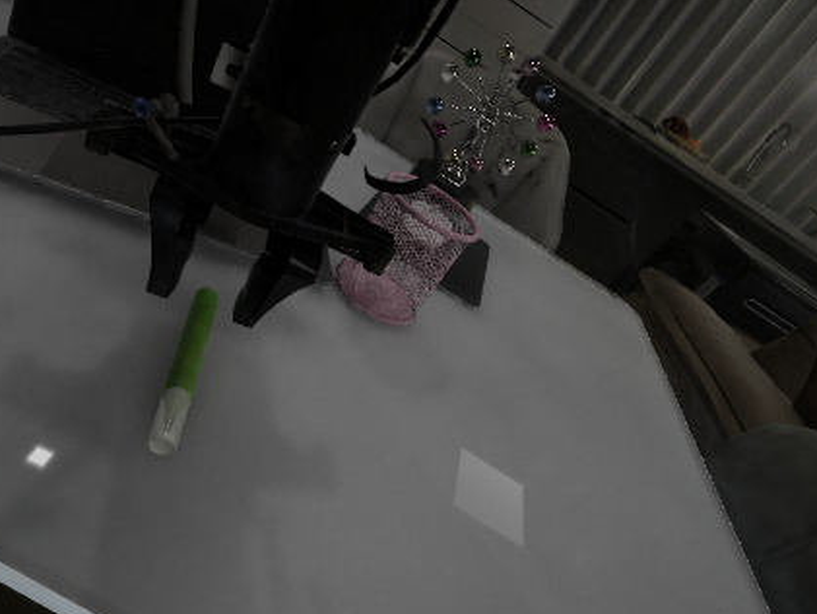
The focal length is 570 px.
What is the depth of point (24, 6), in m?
0.48
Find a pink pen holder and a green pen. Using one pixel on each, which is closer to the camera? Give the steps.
Pink pen holder: pixel (363, 298), depth ≈ 47.7 cm
Green pen: pixel (193, 342), depth ≈ 31.8 cm
Compare the depths: 31.8 < 47.7
Closer: green pen
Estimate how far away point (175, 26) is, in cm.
51.9
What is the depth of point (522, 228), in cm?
96.9
